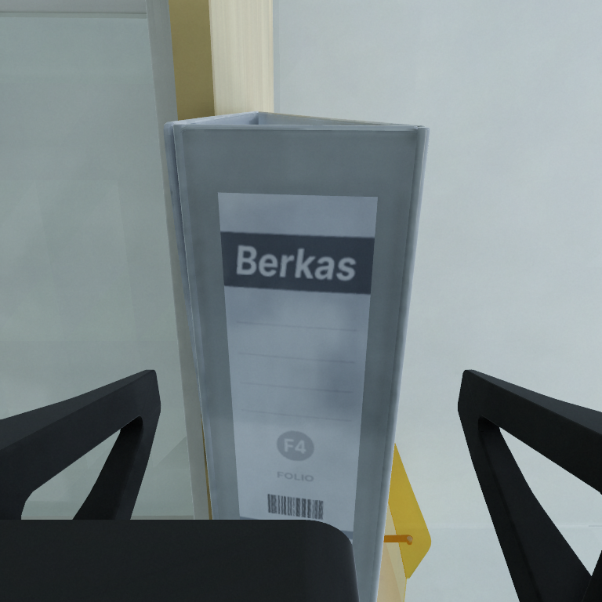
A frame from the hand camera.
How distant is the grey lever arch binder at (326, 226) from point (197, 273)?
Answer:
Approx. 4.5 cm
How long would a straight line from point (505, 550) to point (533, 426) be?
Answer:
Approx. 3.5 cm
How much larger is the depth of the grey lever arch binder at (326, 226) than that of point (533, 426)?
Answer:
Approx. 3.9 cm
Kindly provide the distance between point (7, 505) and point (129, 472).
Answer:
Approx. 4.5 cm
